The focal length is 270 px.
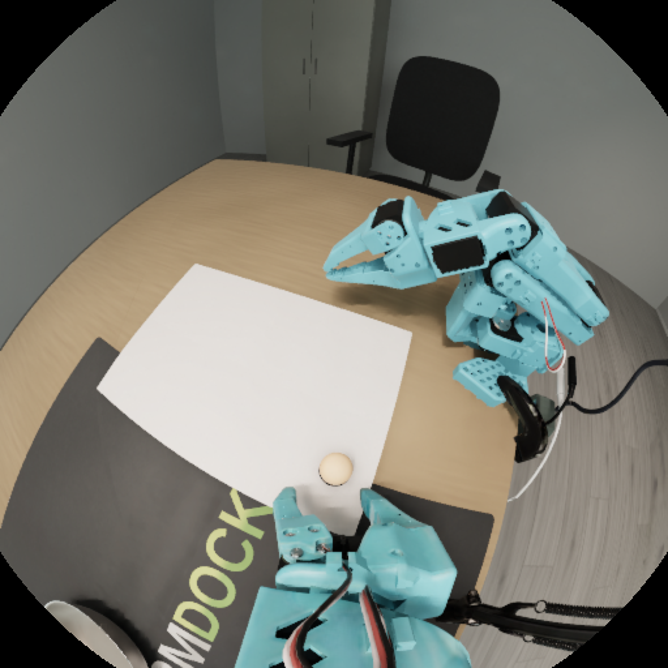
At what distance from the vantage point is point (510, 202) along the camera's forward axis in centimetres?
14.3

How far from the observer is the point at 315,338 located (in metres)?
0.28

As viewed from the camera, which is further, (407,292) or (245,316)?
(407,292)

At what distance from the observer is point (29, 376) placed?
21.3 centimetres

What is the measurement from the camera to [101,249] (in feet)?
1.21

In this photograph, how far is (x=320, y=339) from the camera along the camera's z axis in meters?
0.28

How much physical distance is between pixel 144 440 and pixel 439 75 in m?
1.43

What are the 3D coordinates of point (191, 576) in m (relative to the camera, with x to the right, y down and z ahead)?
(-0.114, 0.193, 0.137)

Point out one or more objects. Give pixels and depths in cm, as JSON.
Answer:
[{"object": "light orange ball", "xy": [335, 476], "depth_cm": 17.9}, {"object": "white paper sheet", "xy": [307, 393], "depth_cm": 24.3}]

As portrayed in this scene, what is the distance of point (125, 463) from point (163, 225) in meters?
0.41

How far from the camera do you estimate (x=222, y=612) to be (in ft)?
0.40

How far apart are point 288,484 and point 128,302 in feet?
1.01

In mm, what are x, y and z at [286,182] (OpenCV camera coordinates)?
(-98, -313, 500)

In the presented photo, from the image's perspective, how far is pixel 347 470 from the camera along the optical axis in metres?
0.18

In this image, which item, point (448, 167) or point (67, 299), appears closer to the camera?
point (67, 299)

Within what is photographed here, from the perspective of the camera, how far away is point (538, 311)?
178 millimetres

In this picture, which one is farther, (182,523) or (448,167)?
(448,167)

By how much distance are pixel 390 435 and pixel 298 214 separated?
36.1 cm
